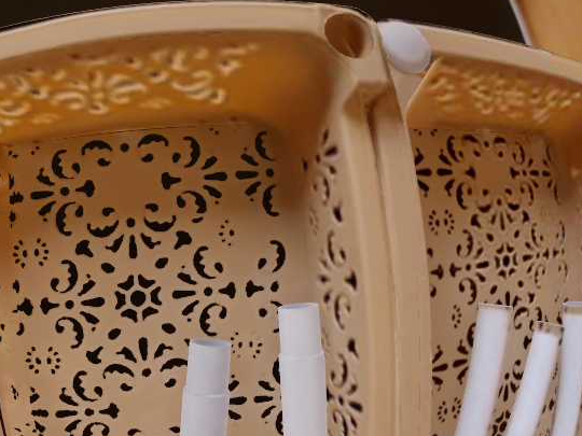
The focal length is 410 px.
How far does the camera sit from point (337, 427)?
0.524ft

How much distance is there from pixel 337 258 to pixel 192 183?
0.066 m

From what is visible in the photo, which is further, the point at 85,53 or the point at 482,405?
the point at 482,405

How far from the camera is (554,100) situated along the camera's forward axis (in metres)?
0.187

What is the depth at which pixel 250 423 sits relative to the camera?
159 millimetres

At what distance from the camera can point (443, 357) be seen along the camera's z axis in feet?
0.617

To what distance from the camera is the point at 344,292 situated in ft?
0.500

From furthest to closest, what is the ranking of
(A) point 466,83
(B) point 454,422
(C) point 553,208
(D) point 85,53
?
(C) point 553,208 → (B) point 454,422 → (A) point 466,83 → (D) point 85,53

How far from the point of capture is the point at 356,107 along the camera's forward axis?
135 mm

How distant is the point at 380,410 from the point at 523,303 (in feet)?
0.416

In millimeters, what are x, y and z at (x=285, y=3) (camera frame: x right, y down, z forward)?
(1, -75, 129)

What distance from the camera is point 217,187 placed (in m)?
0.166

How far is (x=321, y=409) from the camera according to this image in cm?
15.1

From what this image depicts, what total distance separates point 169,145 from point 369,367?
0.118 metres

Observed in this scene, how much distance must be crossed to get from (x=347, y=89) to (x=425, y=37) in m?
0.043

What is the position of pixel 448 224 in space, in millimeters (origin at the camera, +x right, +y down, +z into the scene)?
(80, 2, 195)

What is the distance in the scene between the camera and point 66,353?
142 millimetres

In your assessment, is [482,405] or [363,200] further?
[482,405]

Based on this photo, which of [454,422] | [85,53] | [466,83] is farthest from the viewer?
[454,422]

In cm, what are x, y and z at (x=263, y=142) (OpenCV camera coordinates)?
(-1.1, -3.3, 17.4)

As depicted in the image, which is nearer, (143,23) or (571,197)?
(143,23)

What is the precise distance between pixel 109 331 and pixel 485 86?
0.646 ft
